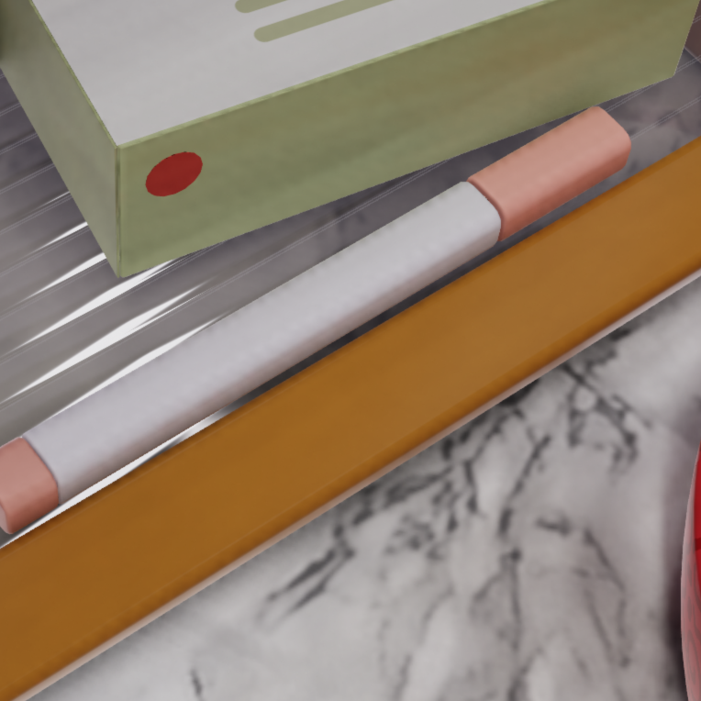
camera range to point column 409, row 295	31 centimetres.
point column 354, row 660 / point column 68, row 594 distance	5 centimetres.
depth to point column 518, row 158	32 centimetres.
